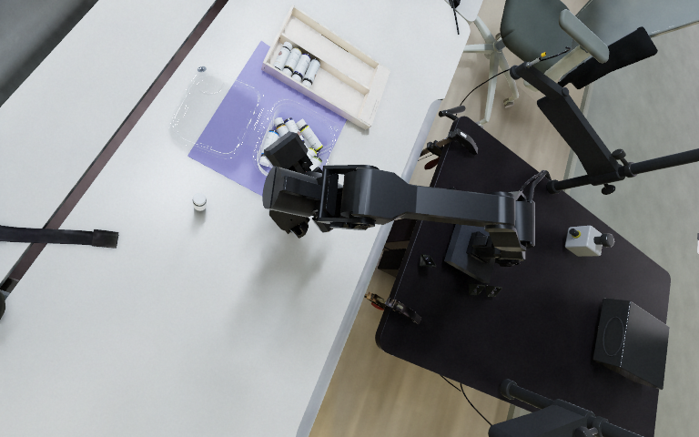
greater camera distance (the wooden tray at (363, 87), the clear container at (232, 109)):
The wooden tray
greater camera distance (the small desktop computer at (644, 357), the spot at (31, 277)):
The small desktop computer at (644, 357)
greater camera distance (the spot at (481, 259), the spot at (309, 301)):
The spot at (481, 259)
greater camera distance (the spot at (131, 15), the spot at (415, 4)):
The spot at (415, 4)
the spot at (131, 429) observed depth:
549 millimetres
